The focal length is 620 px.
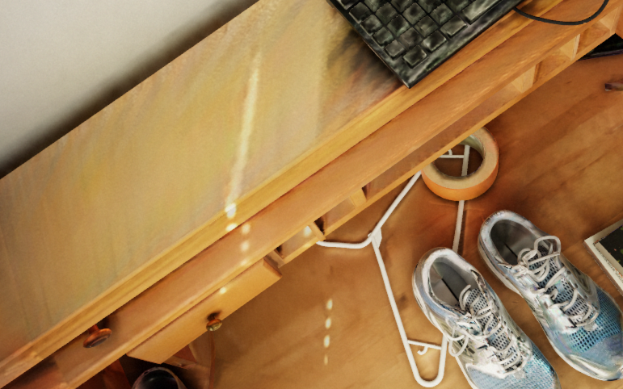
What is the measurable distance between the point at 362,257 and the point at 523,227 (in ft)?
0.794

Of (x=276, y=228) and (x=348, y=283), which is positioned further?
(x=348, y=283)

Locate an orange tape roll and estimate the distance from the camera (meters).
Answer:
(439,182), 0.932 meters

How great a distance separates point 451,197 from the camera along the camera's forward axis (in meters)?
0.956

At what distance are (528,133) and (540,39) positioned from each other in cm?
37.8

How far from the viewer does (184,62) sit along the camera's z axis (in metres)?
0.661

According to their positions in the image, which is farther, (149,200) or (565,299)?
(565,299)

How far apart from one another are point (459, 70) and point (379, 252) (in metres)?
0.426

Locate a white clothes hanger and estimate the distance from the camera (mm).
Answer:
[373,236], 975 mm

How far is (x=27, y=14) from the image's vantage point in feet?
1.884

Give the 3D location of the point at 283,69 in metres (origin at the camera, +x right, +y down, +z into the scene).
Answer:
(-0.029, -0.127, 0.627)

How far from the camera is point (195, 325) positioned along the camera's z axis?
31.09 inches

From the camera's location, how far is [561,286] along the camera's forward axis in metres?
0.806

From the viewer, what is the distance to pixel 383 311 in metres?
0.936

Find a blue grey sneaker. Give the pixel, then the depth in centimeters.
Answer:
(595,351), 79.0 centimeters

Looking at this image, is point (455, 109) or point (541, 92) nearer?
point (455, 109)

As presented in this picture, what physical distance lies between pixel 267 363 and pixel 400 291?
23.0 centimetres

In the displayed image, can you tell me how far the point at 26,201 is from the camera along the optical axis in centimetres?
64.6

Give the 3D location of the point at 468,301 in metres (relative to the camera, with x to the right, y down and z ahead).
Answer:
(0.204, 0.139, 0.813)

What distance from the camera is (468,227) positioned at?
0.951 m
